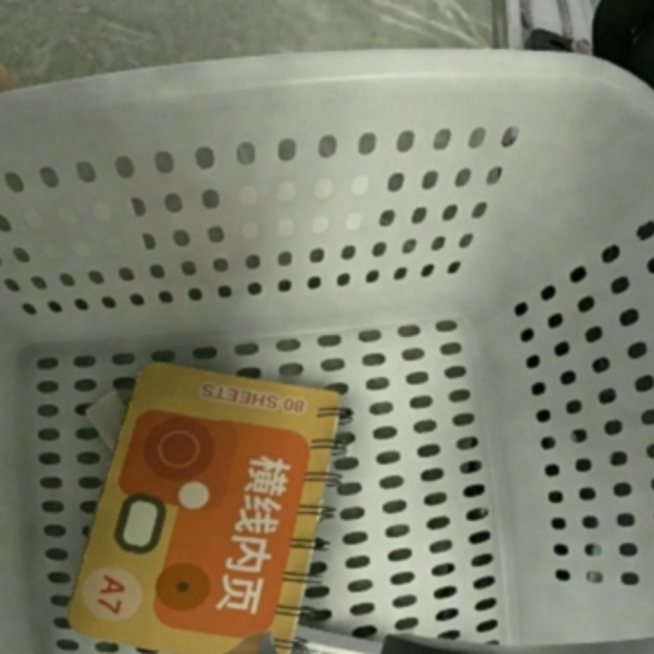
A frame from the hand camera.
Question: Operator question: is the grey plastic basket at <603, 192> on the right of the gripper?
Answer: Yes

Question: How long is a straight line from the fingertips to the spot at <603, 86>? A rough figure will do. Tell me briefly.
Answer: Around 14 cm, I'd say.

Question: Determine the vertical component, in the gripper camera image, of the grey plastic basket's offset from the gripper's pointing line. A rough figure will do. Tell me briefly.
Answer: About 7 cm up.

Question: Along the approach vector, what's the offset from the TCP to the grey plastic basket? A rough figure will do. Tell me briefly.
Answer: About 8 cm along the axis.

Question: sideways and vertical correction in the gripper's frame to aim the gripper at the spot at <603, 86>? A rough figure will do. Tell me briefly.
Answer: Shift 8 cm right and 10 cm up.

